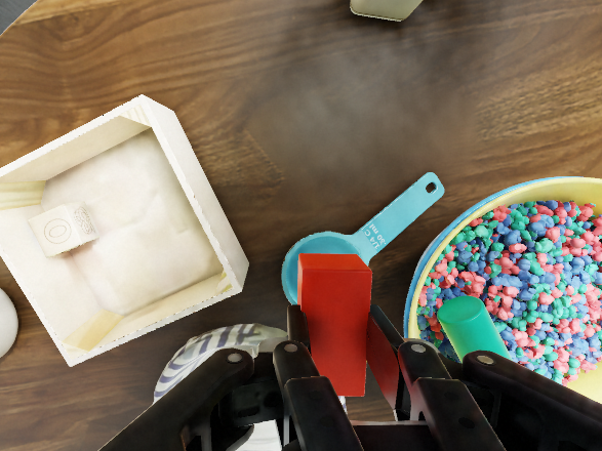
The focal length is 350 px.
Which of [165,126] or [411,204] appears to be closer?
[165,126]

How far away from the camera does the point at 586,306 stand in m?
0.25

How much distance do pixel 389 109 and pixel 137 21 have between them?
7.57 inches

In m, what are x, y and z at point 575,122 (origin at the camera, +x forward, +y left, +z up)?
(0.283, -0.199, 0.075)

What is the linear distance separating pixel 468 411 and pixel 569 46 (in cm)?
29.5

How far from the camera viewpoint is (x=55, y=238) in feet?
0.77

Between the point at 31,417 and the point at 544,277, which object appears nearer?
the point at 544,277

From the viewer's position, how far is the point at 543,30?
0.27m

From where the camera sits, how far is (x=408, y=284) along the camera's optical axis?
0.29m

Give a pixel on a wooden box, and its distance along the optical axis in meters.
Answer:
(156,215), 0.266 meters

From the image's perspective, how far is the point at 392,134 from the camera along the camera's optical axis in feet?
0.90

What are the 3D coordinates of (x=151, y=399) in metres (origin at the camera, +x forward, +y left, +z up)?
(0.296, 0.133, -0.153)

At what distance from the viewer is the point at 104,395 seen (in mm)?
292

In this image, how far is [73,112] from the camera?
0.831 ft

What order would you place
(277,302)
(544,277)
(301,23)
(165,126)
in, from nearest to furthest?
(165,126) < (544,277) < (301,23) < (277,302)

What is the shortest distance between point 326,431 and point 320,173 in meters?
0.22

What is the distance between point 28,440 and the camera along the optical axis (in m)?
0.29

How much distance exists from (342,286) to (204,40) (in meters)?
0.21

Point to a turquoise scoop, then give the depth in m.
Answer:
(416,203), 0.272 m
